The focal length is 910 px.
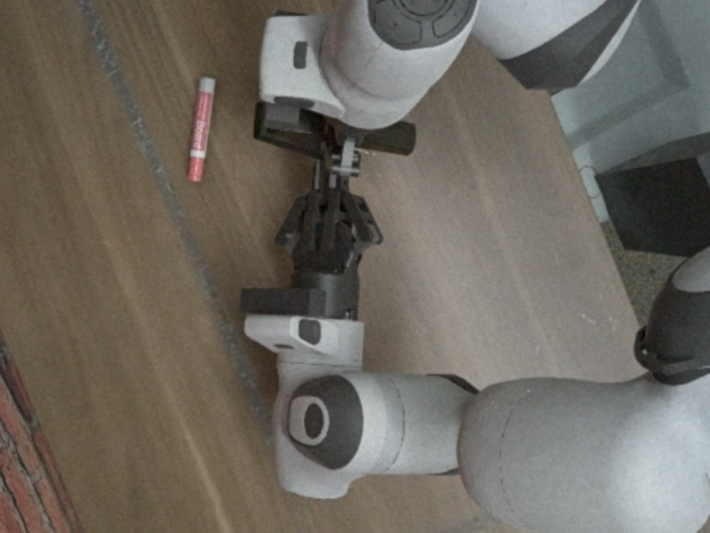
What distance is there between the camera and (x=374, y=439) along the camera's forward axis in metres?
0.812

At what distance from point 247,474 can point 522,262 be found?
1.390 ft

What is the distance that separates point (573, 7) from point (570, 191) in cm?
50.3

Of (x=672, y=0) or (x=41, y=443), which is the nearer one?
(x=41, y=443)

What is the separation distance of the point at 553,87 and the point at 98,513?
0.789 m

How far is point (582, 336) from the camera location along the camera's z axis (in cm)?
109.8

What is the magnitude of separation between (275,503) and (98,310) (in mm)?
323

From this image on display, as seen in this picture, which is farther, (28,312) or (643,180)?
(643,180)

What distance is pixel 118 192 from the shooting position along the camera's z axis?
1.098 meters

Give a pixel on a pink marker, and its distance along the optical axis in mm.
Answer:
(204, 90), 1071 mm

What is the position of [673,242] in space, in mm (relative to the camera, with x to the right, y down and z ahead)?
(455, -34, 1314)

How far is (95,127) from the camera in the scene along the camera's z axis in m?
1.094

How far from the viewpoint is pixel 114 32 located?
1.087m

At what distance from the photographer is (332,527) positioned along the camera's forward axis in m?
1.116

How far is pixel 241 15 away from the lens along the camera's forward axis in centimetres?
108.4

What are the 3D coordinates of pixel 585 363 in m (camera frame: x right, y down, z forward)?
(0.276, 0.116, 1.100)

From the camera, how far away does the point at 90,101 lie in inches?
43.01

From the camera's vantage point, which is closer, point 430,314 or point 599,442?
point 599,442
